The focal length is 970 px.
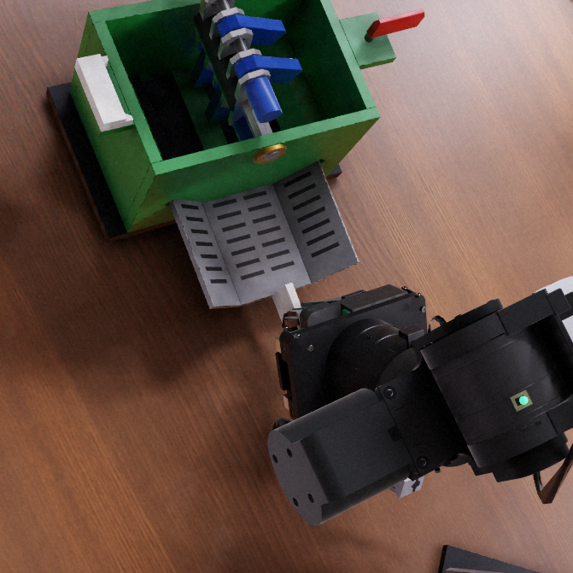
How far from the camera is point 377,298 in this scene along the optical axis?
62.8cm

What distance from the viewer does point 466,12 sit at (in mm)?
887

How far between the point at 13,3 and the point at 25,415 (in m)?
0.306

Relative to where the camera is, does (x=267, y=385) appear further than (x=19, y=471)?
Yes

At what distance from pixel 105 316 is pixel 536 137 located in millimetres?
421

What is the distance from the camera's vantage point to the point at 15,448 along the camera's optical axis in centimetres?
65.3

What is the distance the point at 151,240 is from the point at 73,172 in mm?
73

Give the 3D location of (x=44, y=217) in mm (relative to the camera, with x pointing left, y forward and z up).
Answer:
(170, 707, 48)

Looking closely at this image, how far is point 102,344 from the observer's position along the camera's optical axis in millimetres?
692

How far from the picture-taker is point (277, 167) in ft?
2.309

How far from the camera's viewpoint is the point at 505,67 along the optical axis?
2.900ft

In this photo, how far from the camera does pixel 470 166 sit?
33.06 inches

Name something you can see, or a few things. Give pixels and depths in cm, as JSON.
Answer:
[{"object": "blue hammer", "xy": [270, 31], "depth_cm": 66.0}, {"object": "grey slotted plate", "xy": [296, 229], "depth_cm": 73.4}]

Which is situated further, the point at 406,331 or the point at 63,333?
the point at 63,333

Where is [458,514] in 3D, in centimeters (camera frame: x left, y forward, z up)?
(-13.3, 74.0, -17.7)

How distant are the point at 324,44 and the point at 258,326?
0.208 m

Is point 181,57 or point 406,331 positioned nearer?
point 406,331

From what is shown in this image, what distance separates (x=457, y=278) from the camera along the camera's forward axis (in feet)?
2.633
